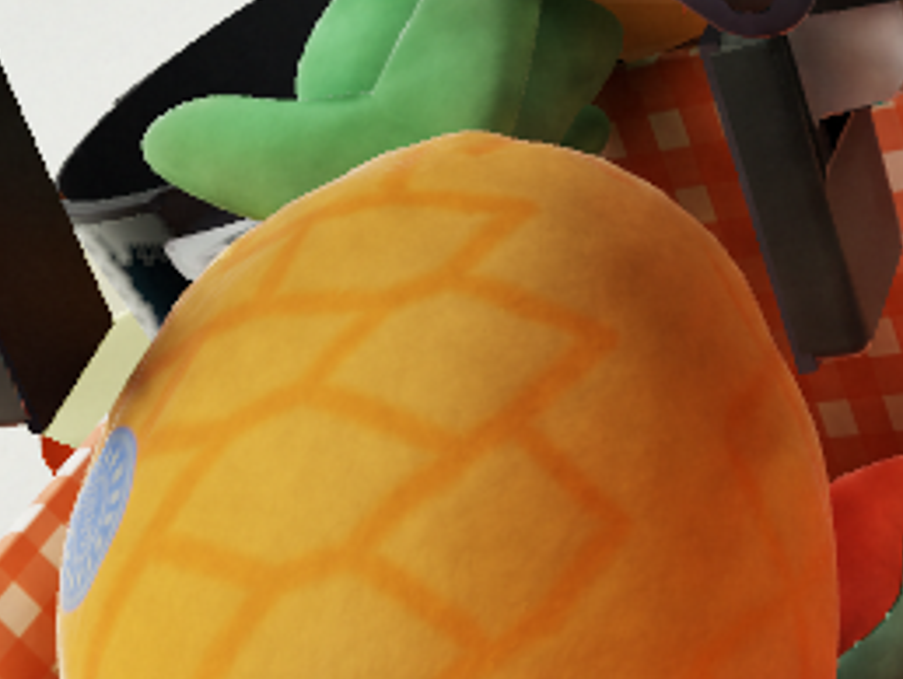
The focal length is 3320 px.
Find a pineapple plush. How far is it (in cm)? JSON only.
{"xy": [432, 530], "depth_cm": 32.9}
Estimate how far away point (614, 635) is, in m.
0.332
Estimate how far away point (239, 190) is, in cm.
40.0
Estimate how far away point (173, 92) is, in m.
0.585
